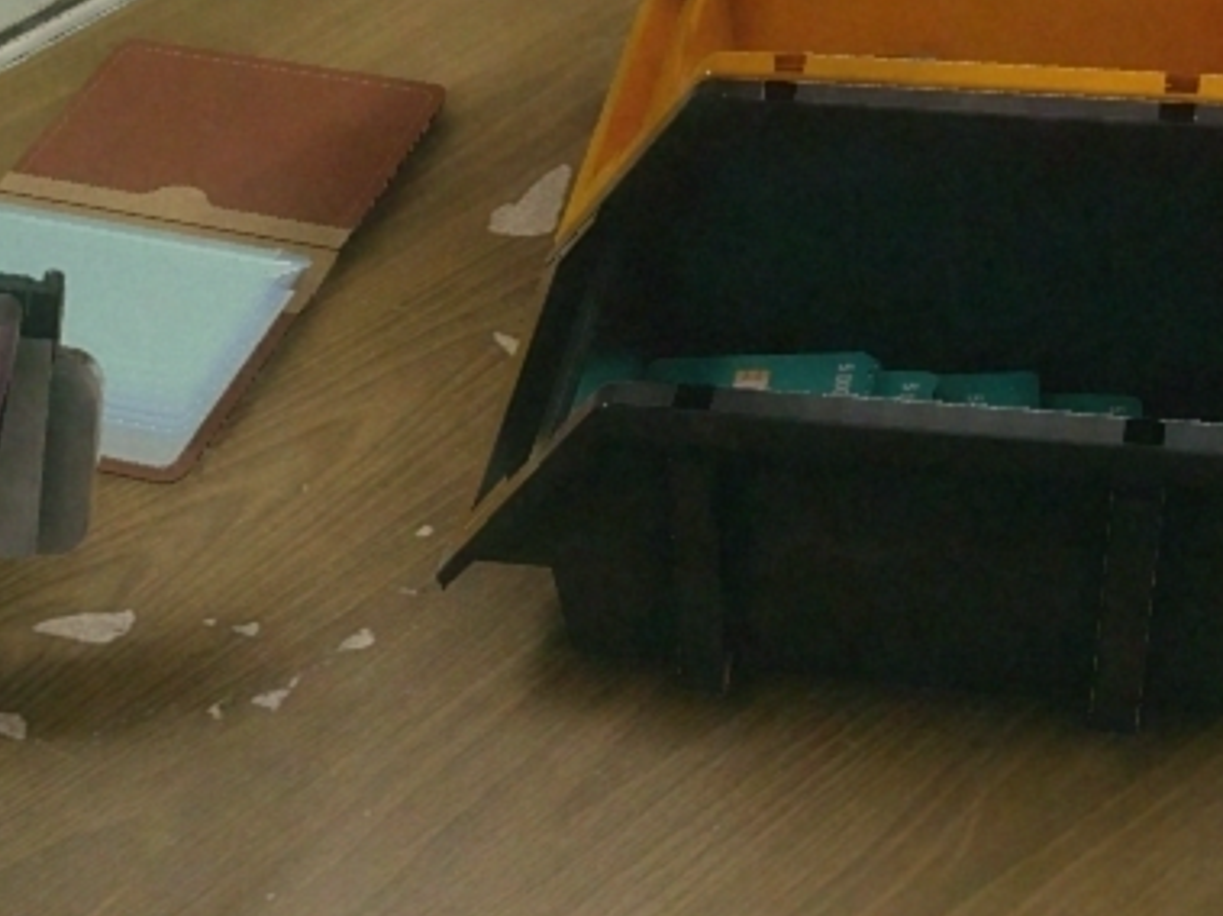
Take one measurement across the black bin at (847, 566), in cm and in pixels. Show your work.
Real size ≈ 13.4 cm
Edge pixels: (870, 680), (902, 87)
Size in the image = √((902 - 870)² + (680 - 87)²) = 594 px
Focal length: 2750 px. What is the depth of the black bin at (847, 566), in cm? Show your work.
Distance = focal length · real size / size in the image = 2750 · 13.4 / 594 = 62.0 cm
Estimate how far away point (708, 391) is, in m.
0.551
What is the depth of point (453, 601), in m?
0.630
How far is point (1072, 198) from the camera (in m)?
0.619
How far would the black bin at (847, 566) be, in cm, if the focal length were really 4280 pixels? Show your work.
Distance = focal length · real size / size in the image = 4280 · 13.4 / 594 = 96.6 cm
